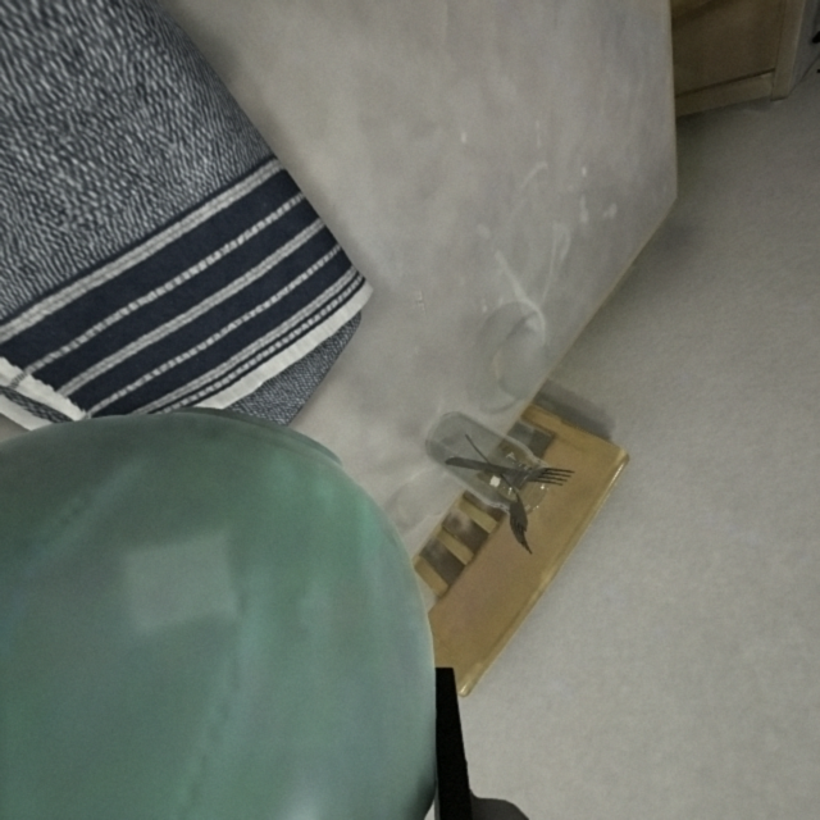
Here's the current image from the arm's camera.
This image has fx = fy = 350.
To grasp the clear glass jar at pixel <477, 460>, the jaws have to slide right.
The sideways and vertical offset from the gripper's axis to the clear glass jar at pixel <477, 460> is 69 mm to the right and 23 mm down.
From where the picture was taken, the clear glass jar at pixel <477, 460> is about 373 mm away.
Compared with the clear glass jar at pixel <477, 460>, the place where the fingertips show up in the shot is lower.
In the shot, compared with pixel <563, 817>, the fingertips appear higher.
